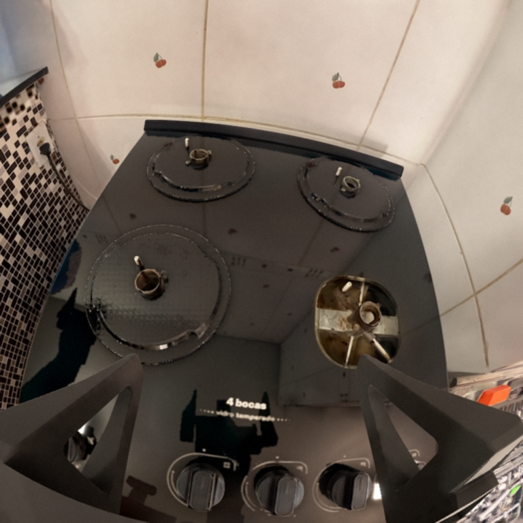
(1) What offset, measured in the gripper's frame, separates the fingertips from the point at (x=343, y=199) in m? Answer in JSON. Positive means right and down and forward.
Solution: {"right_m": 0.138, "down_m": -0.036, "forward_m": 0.283}
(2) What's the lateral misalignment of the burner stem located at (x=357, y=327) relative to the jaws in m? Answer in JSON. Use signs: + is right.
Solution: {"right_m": 0.115}
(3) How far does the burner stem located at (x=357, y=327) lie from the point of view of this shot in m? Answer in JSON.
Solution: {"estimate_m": 0.262}
